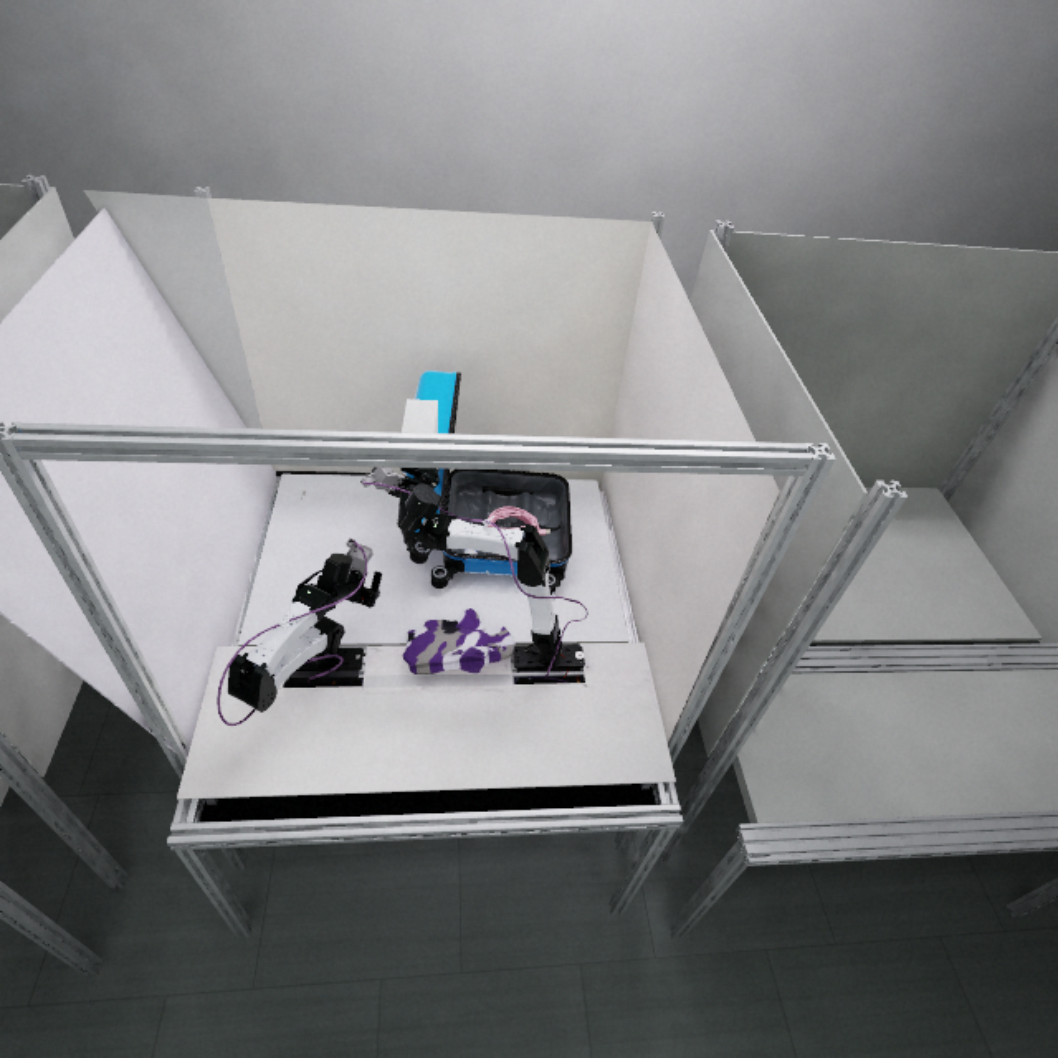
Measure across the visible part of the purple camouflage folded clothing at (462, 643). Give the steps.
True size ~ 30.3 cm
Edge pixels: (405, 660), (507, 631)
Size in the image = sqrt((507 - 405)**2 + (660 - 631)**2) = 106 px
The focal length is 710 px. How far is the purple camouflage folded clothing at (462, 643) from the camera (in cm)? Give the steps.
Depth = focal length * true size / size in the image = 710 * 30.3 / 106 = 203.0 cm
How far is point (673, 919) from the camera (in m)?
2.221
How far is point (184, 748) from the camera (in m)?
1.726
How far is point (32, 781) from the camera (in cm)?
171.2
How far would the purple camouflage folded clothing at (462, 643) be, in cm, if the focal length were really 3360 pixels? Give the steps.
Depth = focal length * true size / size in the image = 3360 * 30.3 / 106 = 960.5 cm
